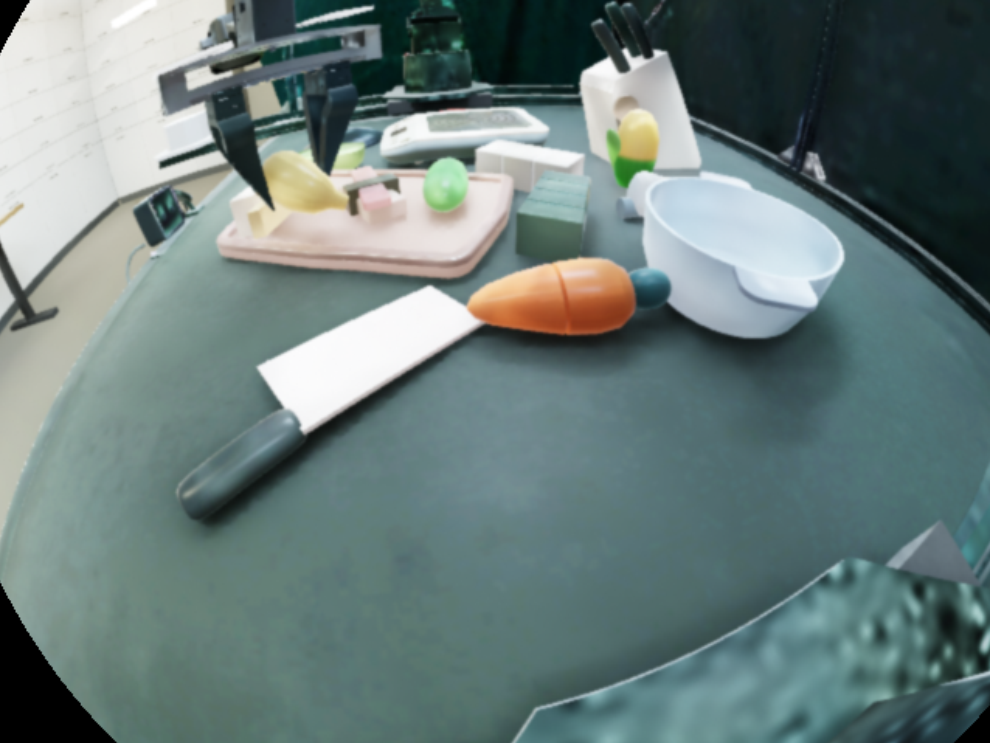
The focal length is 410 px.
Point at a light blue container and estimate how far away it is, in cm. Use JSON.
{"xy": [720, 270], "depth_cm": 17.0}
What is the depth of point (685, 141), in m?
0.416
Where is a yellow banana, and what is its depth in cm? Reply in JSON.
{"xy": [284, 177], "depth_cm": 20.6}
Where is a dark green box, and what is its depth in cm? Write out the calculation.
Pixel: (551, 200)
Edges: (518, 210), (586, 221)
Size in pixels = sqrt((586 - 518)^2 + (221 - 210)^2) = 69 px
Real size ≈ 4.1 cm
Depth = focal length * real size / size in pixels = 410 * 4.1 / 69 = 24.4 cm
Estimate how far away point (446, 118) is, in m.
0.447
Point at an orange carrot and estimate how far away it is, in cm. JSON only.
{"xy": [609, 300], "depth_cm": 18.0}
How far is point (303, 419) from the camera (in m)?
0.141
